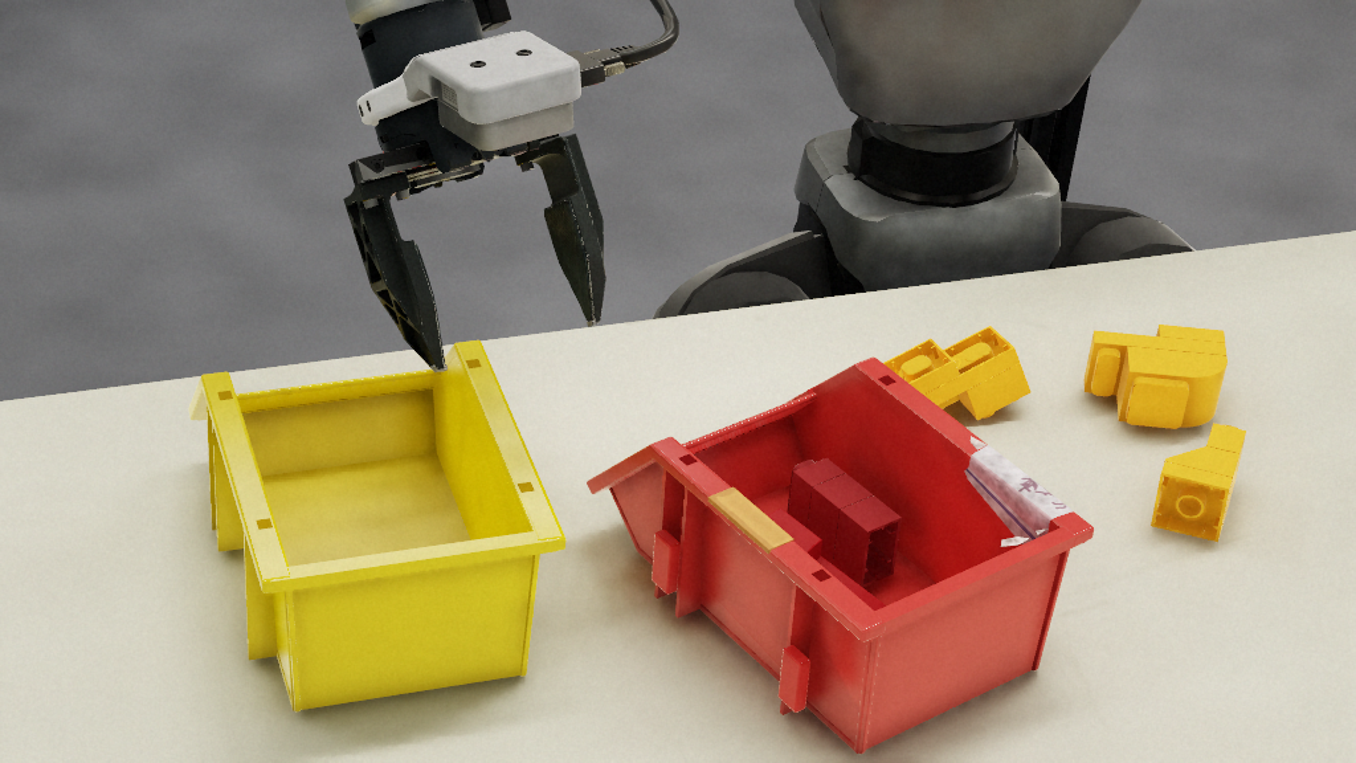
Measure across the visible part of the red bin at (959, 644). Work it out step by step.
Physical size ≈ 13.2 cm
Edges: (743, 648), (957, 420)
Size in the image = √((957 − 743)² + (648 − 420)²) = 313 px
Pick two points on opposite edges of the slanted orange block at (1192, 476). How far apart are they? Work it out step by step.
Physical size ≈ 3.2 cm
Edges: (1162, 469), (1233, 486)
Size in the image = √((1233 − 1162)² + (486 − 469)²) = 73 px
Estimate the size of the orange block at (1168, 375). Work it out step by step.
Physical size ≈ 6.3 cm
Edges: (1085, 368), (1222, 381)
Size in the image = √((1222 − 1085)² + (381 − 368)²) = 138 px
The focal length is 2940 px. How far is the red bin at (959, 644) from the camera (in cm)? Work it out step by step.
Distance = focal length × physical size ÷ size in the image = 2940 × 13.2 ÷ 313 = 124.0 cm
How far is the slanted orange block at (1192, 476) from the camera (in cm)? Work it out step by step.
Distance = focal length × physical size ÷ size in the image = 2940 × 3.2 ÷ 73 = 128.9 cm
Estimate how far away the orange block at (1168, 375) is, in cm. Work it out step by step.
Distance = focal length × physical size ÷ size in the image = 2940 × 6.3 ÷ 138 = 134.2 cm
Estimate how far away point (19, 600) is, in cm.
122.8
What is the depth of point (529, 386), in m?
1.373
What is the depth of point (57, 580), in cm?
124.0
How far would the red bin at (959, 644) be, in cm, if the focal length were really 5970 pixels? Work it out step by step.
Distance = focal length × physical size ÷ size in the image = 5970 × 13.2 ÷ 313 = 251.8 cm
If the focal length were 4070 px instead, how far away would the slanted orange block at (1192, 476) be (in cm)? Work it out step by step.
Distance = focal length × physical size ÷ size in the image = 4070 × 3.2 ÷ 73 = 178.4 cm
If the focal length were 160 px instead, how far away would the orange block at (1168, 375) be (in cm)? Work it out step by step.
Distance = focal length × physical size ÷ size in the image = 160 × 6.3 ÷ 138 = 7.3 cm
